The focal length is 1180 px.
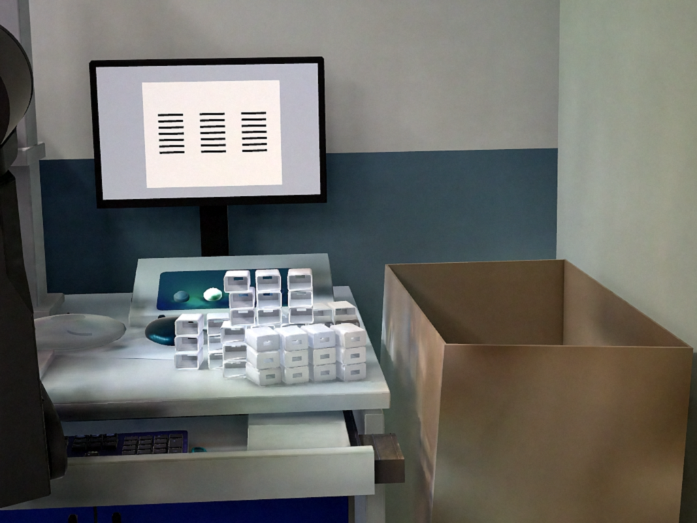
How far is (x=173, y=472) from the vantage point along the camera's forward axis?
1.404 metres

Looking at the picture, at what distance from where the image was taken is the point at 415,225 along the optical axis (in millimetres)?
2258

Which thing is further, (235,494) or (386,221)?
(386,221)

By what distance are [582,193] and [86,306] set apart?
90.1cm

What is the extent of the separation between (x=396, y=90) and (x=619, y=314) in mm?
734

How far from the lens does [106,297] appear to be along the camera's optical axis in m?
2.165

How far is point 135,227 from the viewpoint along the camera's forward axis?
7.278 feet

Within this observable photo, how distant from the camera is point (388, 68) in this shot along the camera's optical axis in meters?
2.203

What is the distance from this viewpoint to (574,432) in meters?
1.411

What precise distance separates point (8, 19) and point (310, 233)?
671mm

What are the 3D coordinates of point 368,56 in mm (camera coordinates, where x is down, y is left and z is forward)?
(-381, -37, 2197)

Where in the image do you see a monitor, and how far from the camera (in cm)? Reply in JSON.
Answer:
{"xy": [228, 113], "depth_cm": 208.1}

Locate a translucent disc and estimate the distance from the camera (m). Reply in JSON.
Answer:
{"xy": [79, 332], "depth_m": 1.773}

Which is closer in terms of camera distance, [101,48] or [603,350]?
[603,350]

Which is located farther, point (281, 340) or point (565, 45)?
point (565, 45)

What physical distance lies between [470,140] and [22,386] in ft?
4.273

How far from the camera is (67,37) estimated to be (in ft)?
7.052

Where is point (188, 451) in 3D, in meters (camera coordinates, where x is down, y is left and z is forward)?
(0.246, 0.207, 1.528)

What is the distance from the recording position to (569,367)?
139.9 centimetres
